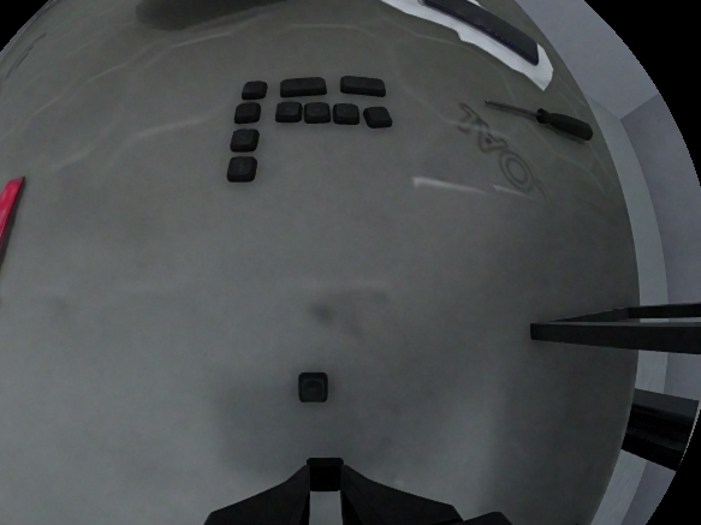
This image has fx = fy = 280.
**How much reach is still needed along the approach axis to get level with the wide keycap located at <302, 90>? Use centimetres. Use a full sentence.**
For the fingertips to be even with the wide keycap located at <302, 90>, the arm must advance 4.0 centimetres.

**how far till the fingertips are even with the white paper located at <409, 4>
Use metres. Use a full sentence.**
Projected onto the approach axis, the distance from the fingertips to the white paper located at <409, 4> comes to 0.048 metres.

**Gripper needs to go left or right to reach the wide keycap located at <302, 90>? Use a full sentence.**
The lateral correction needed for the wide keycap located at <302, 90> is to the left.

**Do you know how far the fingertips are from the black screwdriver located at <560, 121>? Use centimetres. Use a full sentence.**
The separation between the fingertips and the black screwdriver located at <560, 121> measures 35.3 centimetres.

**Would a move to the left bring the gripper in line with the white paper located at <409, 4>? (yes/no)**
no

